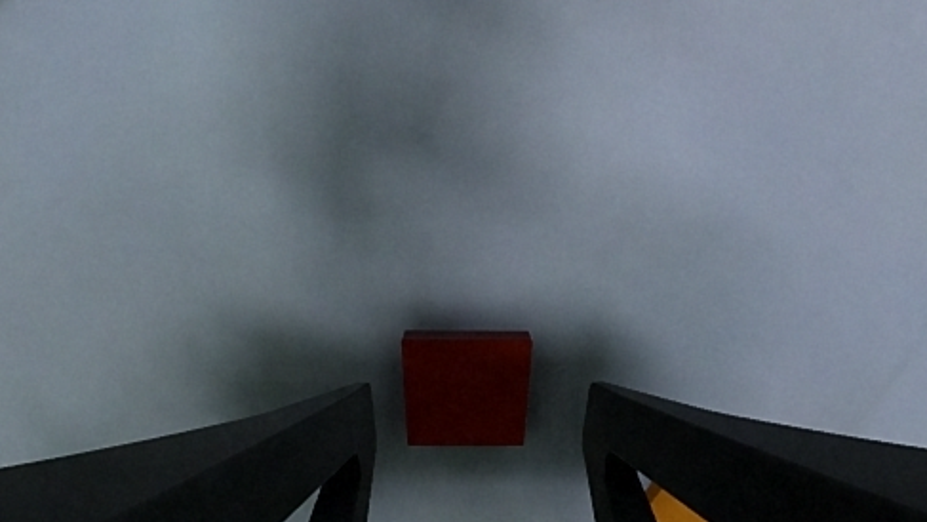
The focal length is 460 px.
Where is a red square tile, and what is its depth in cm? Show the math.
Position in the image: (469, 402)
Edge pixels: (404, 387), (529, 387)
Size in pixels = 529 - 404 = 125 px
Actual size ≈ 2.6 cm
Depth = focal length × actual size / size in pixels = 460 × 2.6 / 125 = 9.6 cm
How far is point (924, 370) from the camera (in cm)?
10.1
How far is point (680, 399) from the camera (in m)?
0.101
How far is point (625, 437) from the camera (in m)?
0.062
